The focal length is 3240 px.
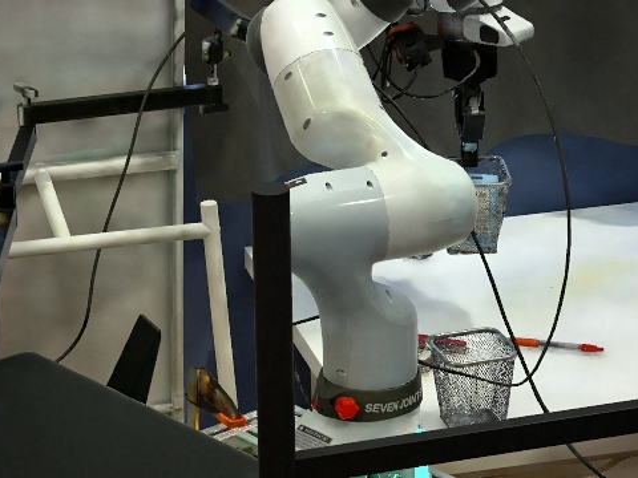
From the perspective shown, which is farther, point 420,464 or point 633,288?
point 633,288

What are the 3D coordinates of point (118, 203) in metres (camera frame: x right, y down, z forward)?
(-0.269, -0.047, 4.355)

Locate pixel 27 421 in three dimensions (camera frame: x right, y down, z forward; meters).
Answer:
(-0.319, 0.200, 3.540)

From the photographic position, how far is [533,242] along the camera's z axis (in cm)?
470.0

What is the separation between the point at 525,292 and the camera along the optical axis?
4.523m

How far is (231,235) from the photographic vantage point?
4697mm

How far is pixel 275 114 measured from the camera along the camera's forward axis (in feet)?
14.971

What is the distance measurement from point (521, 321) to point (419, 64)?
1.386 ft

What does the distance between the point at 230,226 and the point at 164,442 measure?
4.035 ft

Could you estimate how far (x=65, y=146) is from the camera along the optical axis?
429.0 centimetres

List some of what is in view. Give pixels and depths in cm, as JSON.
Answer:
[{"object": "pen", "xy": [564, 345], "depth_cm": 432.8}, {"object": "mesh basket", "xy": [501, 194], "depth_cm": 437.2}]

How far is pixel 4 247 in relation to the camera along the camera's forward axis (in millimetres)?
3887

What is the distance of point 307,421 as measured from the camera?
3714mm

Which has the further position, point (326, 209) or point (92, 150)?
point (92, 150)

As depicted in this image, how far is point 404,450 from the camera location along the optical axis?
325.2 centimetres

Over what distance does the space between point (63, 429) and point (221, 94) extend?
0.840 meters

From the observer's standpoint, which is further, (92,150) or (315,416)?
(92,150)

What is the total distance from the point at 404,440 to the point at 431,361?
1023 millimetres
